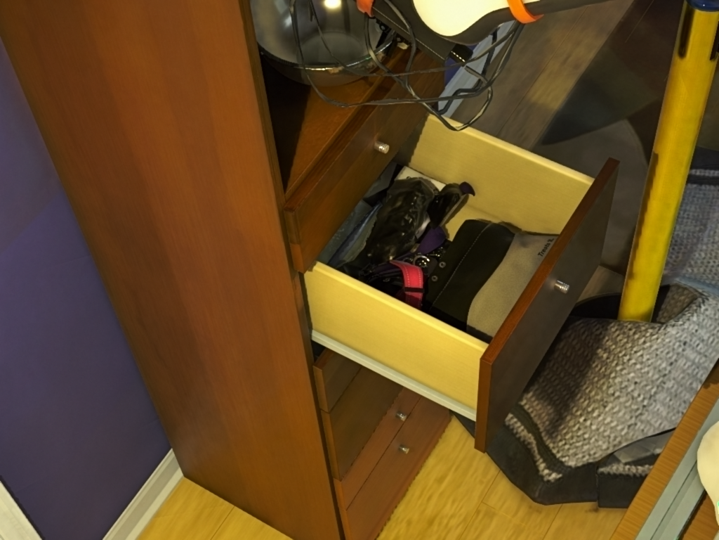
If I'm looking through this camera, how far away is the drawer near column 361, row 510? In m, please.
2.10 m
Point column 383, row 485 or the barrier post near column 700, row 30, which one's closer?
the barrier post near column 700, row 30
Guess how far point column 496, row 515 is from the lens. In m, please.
2.29 m
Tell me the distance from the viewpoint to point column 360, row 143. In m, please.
1.44 m
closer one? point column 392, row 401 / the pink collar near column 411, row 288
the pink collar near column 411, row 288
